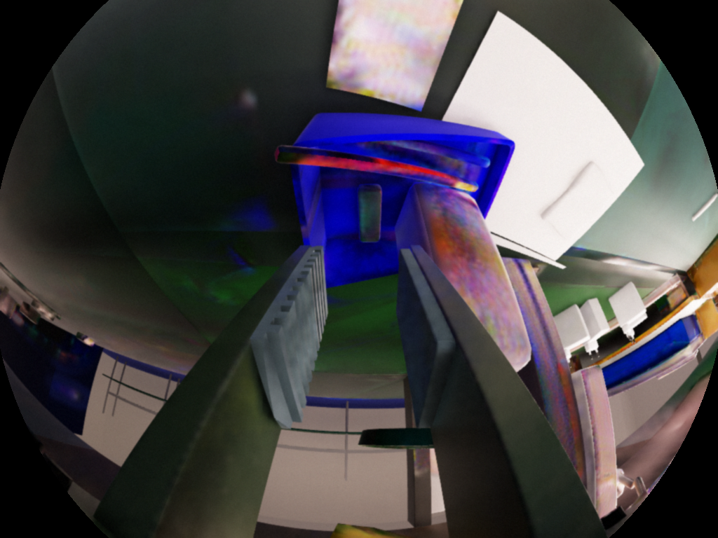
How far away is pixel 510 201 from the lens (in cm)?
17.1

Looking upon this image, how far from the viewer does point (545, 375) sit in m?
0.147

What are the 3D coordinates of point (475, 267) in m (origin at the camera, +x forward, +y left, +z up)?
(0.114, -0.056, 0.001)

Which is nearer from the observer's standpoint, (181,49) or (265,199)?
(181,49)

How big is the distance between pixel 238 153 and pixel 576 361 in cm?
98.4

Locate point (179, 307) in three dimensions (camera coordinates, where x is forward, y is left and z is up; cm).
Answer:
(32.0, 27.6, -6.0)

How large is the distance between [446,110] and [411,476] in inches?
23.56

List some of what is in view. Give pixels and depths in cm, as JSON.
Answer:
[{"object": "blue pen", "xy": [453, 155], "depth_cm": 13.6}, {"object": "red pen", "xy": [287, 153], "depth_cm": 9.0}, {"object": "white cloth", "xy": [592, 185], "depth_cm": 13.9}]

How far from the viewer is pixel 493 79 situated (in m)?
0.103

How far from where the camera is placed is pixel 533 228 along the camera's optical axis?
0.192 meters

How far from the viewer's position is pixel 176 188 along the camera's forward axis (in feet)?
0.531

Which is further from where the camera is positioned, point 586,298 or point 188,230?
point 586,298

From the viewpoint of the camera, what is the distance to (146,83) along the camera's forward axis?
91 mm

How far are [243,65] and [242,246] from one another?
6.15 inches

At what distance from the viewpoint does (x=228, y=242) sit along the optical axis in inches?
8.39

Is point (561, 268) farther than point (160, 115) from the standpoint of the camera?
Yes

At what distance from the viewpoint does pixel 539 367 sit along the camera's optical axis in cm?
15.2

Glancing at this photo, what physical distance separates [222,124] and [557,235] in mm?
298
